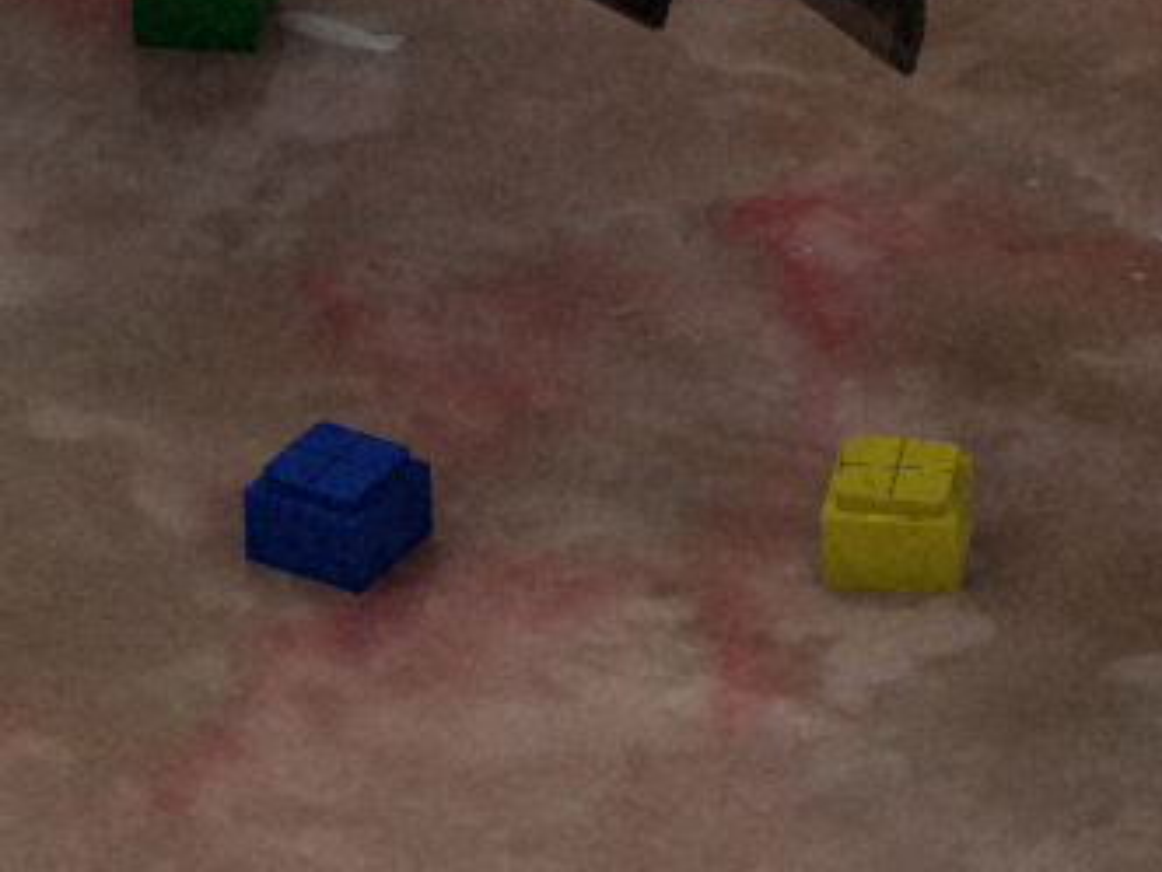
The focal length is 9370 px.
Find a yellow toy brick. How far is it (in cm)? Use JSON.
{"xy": [869, 523], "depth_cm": 217.7}
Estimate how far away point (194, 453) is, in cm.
223.2
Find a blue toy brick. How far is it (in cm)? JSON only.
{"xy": [376, 513], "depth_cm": 217.6}
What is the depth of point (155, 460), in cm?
222.9
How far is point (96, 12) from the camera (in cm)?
241.5
